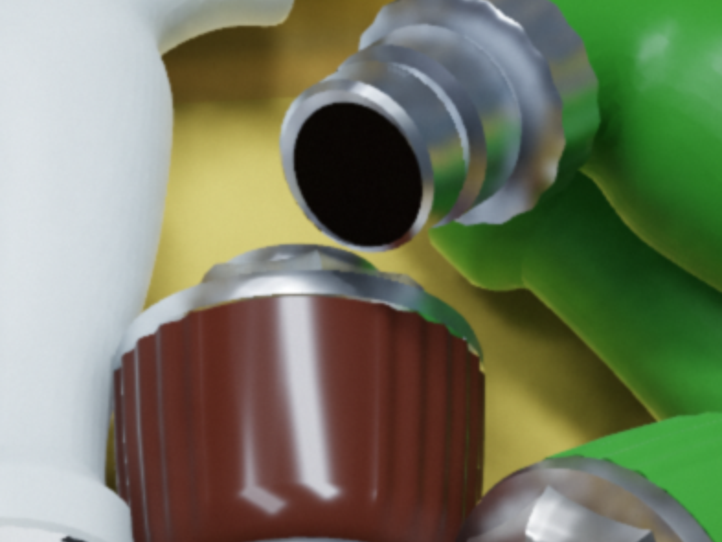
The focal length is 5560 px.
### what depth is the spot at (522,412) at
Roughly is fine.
roughly 0.56 metres

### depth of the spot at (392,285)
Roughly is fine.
roughly 0.52 metres

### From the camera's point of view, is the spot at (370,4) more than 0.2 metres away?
yes

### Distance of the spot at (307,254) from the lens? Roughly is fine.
roughly 0.52 metres

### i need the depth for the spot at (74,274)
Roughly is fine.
roughly 0.53 metres

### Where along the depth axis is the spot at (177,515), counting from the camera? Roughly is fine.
roughly 0.51 metres

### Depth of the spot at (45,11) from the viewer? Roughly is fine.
roughly 0.54 metres

